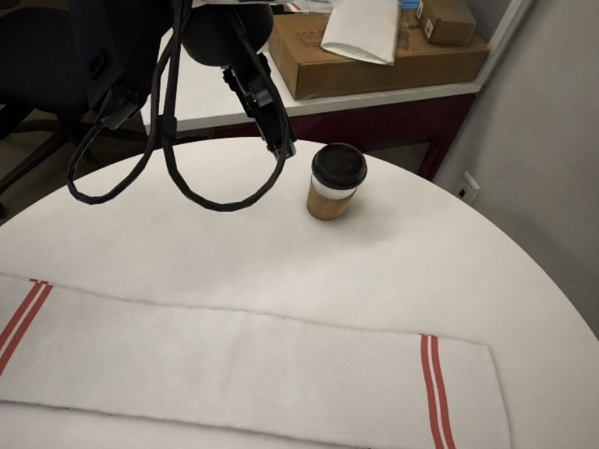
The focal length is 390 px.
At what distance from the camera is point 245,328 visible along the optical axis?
49.0 centimetres

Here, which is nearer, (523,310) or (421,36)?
(523,310)

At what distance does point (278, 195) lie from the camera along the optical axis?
0.635 m

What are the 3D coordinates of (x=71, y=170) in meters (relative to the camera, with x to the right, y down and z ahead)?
(-0.139, -0.033, 0.238)

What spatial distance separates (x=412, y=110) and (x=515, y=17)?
25.8 centimetres

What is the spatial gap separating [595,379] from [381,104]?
615 millimetres

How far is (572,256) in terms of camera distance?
82.4 centimetres

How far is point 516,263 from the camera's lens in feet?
2.010

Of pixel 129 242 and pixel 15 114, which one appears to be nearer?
pixel 129 242

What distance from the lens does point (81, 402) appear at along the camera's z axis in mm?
421

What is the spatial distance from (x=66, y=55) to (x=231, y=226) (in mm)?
975

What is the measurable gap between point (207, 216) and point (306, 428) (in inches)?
12.72

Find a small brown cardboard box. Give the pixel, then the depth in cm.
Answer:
[453, 14], 80.5 cm

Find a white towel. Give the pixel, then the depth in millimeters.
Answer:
(132, 377), 447 millimeters

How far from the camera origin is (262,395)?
0.448 metres

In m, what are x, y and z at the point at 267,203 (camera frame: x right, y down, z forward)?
(-0.051, -0.033, 0.622)

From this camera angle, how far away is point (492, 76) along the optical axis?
3.020 feet

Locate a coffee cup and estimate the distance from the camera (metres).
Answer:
(327,203), 0.578 metres

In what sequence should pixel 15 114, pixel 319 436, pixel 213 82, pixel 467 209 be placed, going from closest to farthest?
pixel 319 436 < pixel 467 209 < pixel 213 82 < pixel 15 114

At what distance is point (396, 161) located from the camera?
137.7 centimetres
